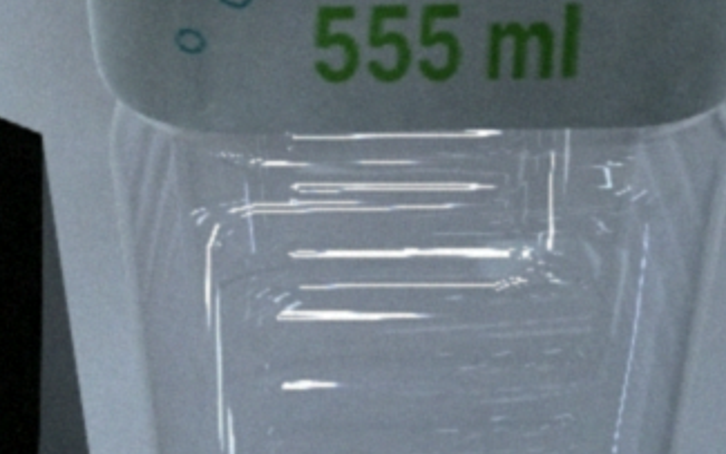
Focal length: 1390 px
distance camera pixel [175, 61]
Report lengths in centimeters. 12
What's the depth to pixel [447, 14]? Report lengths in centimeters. 12
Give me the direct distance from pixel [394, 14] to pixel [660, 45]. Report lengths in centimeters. 2
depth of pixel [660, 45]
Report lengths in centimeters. 12
